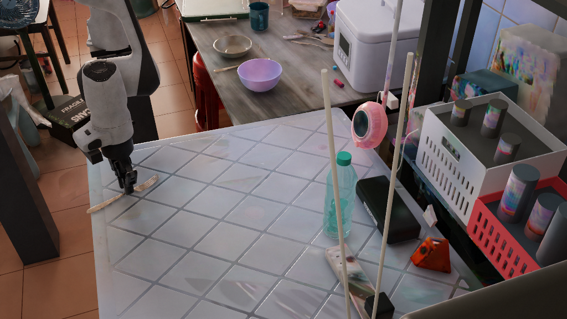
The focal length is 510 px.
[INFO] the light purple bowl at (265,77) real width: 0.4 feet
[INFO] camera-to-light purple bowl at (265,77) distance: 5.8 feet
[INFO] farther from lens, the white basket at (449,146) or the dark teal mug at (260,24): the dark teal mug
